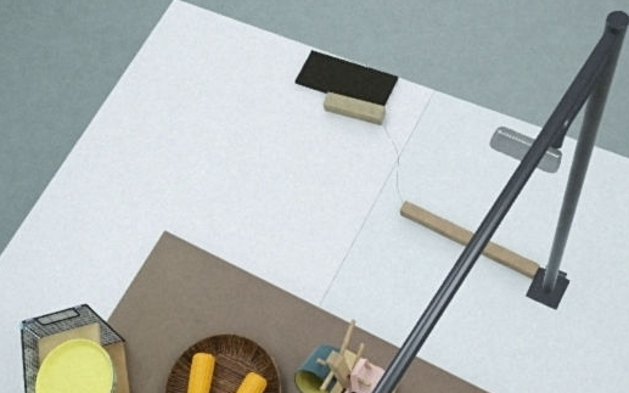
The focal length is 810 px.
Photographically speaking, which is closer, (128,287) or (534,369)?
(534,369)

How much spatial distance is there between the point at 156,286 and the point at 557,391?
98.3 cm

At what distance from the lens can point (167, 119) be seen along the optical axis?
224.3cm

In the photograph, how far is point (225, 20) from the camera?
7.736 feet

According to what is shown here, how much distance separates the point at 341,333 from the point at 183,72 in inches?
35.29

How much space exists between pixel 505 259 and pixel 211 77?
3.153ft

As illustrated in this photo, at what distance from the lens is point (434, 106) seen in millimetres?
2124

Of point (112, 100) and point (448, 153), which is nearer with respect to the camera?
point (448, 153)

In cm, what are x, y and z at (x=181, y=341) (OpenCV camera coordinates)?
(-32.2, 35.1, 195.9)

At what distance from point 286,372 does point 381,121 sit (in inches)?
27.17

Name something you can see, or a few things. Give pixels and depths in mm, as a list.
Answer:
- beige rectangular block (344, 106): 2126 mm
- yellow plate (80, 376): 1766 mm

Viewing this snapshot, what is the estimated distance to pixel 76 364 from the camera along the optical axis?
1779mm

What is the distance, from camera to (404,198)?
2026 millimetres

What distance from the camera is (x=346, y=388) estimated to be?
1722 mm

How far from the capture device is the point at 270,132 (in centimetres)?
217.2

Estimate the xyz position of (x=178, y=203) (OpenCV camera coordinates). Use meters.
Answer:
(-0.357, 0.019, 2.125)

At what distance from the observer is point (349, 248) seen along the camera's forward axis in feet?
6.54

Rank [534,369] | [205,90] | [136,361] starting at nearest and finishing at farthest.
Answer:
[534,369] < [136,361] < [205,90]
